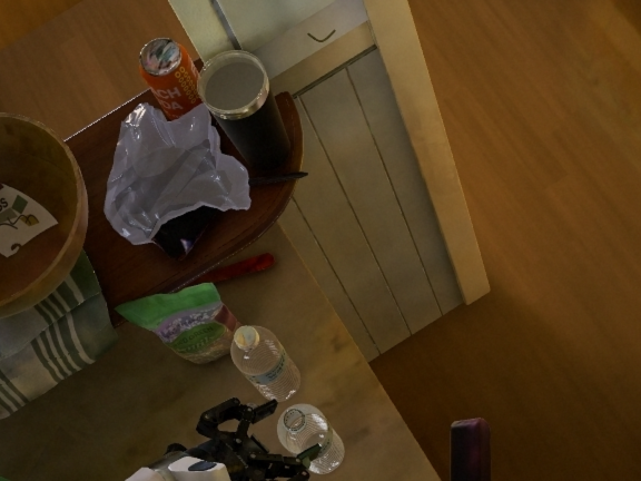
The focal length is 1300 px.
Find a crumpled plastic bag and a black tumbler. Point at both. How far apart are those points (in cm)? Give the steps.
Crumpled plastic bag: pixel (181, 164), depth ≈ 168.5 cm
Black tumbler: pixel (263, 123), depth ≈ 162.2 cm
Difference in the image plane ≈ 12.0 cm
Depth difference = 168.5 - 162.2 = 6.3 cm
Distance = √(difference in the image plane² + depth difference²) = √(12.0² + 6.3²) = 13.6 cm
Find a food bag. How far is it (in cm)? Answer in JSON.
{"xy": [178, 314], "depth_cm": 166.2}
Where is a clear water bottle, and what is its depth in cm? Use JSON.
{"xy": [297, 431], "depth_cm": 155.7}
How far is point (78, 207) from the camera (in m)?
1.607
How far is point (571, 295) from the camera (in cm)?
269.9
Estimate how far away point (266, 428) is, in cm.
176.1
